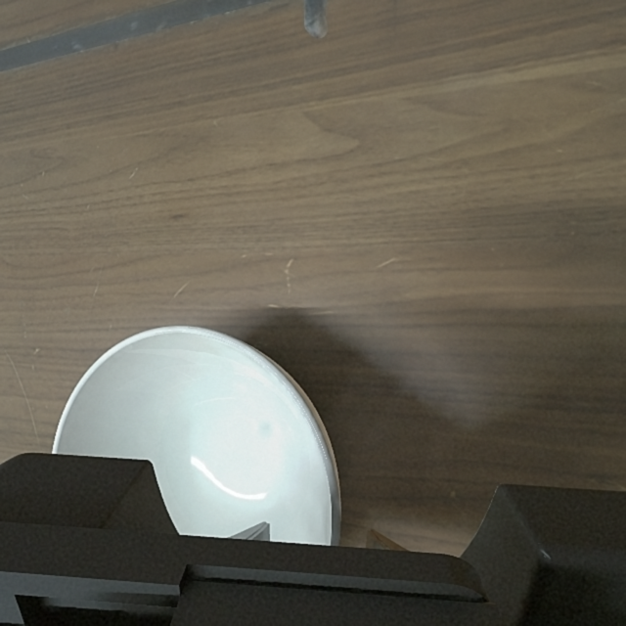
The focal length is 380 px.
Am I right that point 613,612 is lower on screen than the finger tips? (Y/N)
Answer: Y.
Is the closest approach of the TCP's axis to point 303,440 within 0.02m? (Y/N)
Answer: Y.
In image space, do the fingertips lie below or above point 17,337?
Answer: Below.
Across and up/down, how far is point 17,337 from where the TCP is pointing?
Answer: 0.23m left, 0.02m up.
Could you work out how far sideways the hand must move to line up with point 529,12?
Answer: 0.10m right.
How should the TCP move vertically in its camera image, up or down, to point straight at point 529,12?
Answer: Up.
